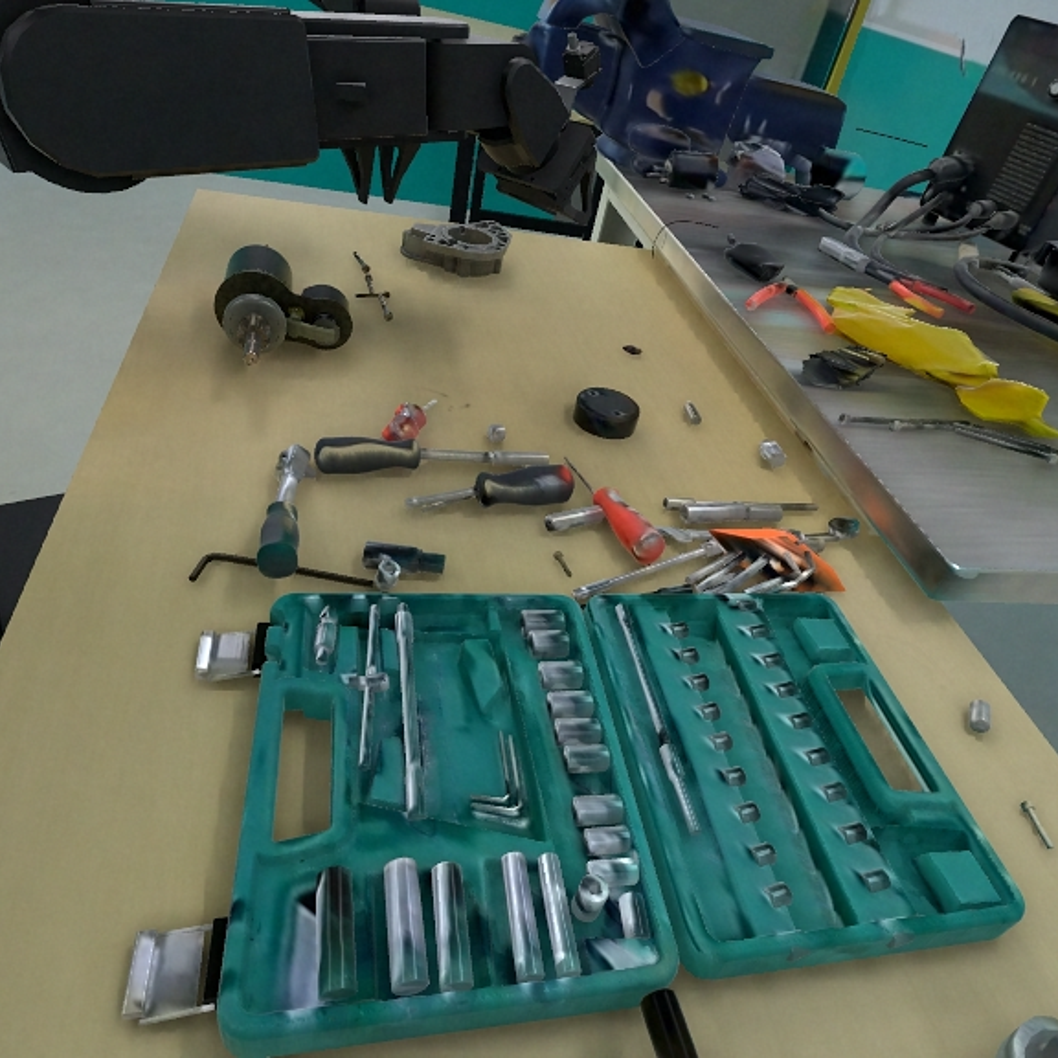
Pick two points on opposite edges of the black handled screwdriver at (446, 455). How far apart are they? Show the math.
True size ≈ 18.8 cm
Edge pixels: (314, 455), (549, 455)
Apparent size = 549 − 314 = 235 px
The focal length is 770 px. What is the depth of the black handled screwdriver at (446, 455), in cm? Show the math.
Distance from the camera = focal length × true size / apparent size = 770 × 18.8 / 235 = 61.6 cm
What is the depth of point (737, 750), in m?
0.453
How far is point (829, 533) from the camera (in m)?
0.651
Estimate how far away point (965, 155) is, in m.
1.319
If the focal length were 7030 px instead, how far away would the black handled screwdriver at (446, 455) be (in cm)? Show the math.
Distance from the camera = focal length × true size / apparent size = 7030 × 18.8 / 235 = 562.4 cm
